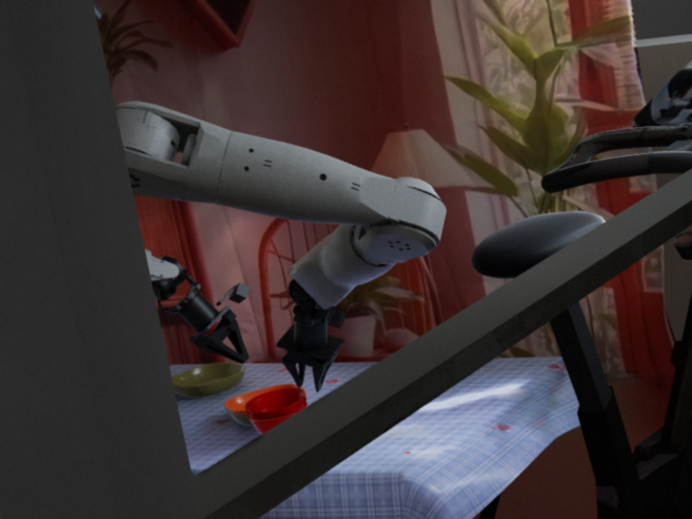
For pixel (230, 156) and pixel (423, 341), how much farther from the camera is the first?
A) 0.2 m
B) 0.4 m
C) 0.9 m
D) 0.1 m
C
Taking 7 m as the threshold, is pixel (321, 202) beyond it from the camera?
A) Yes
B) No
B
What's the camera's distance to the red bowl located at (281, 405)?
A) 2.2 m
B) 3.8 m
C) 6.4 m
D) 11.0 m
B
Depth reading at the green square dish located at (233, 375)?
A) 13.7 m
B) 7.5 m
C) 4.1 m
C
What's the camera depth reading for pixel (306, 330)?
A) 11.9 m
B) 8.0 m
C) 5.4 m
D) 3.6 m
D
